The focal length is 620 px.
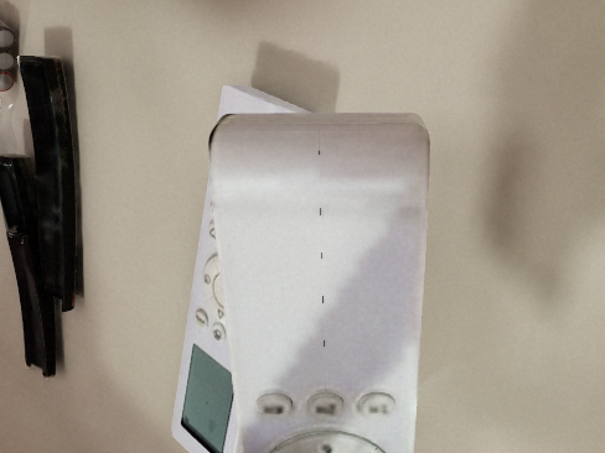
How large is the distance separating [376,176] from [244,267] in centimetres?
3.2

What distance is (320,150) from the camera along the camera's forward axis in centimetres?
11.4

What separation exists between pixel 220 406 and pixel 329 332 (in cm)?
19.1

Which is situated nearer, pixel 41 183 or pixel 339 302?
pixel 339 302

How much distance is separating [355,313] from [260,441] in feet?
0.134

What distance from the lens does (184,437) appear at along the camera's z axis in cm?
32.9

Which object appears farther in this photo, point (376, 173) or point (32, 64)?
point (32, 64)

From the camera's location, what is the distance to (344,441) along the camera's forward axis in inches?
5.56

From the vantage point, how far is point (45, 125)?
40.9cm

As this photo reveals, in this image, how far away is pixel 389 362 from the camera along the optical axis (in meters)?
0.132

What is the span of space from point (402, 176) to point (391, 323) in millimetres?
32

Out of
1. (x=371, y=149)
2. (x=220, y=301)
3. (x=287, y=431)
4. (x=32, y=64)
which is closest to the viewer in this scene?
(x=371, y=149)

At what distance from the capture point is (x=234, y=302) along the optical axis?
127mm

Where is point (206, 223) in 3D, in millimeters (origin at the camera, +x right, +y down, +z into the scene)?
(-43, -1, 290)

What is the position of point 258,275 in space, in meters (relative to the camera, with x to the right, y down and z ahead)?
(-0.009, 0.010, 0.124)

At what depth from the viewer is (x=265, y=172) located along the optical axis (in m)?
0.115

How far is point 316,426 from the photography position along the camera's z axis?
14.1 cm
